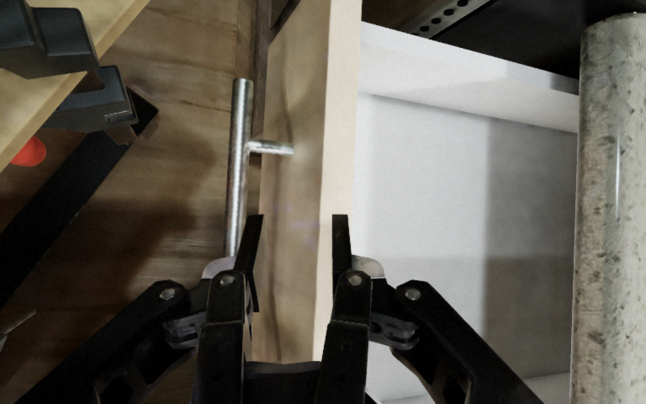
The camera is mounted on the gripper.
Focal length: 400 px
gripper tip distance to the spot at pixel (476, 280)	9.3 in
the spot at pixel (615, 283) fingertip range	7.6 in
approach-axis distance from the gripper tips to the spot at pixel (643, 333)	0.5 in
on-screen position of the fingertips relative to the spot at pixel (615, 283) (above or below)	above
